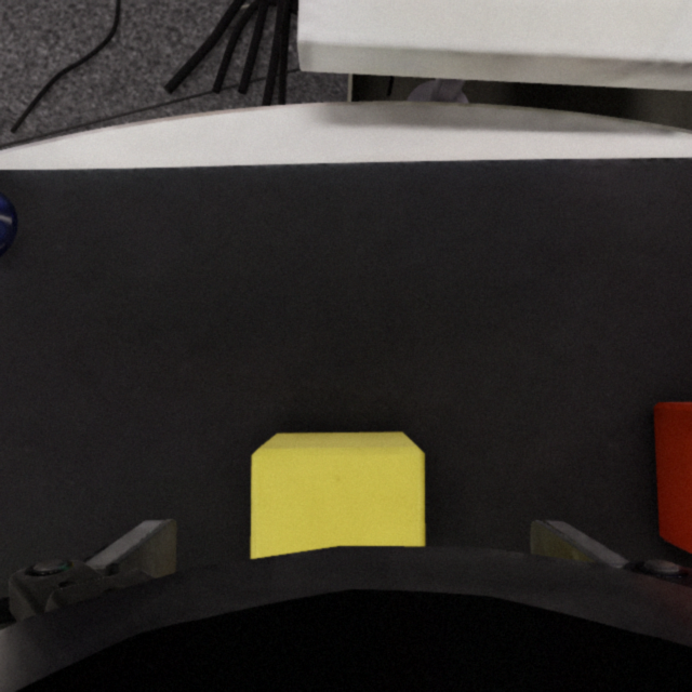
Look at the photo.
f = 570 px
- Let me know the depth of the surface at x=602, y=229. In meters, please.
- Around 0.217m
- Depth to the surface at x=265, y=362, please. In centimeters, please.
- Around 21.4cm
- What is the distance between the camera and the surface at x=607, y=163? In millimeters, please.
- Around 219mm
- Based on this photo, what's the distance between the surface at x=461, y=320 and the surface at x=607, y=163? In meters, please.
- Around 0.083m
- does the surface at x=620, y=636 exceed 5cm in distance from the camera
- No
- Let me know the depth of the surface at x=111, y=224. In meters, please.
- Around 0.216m
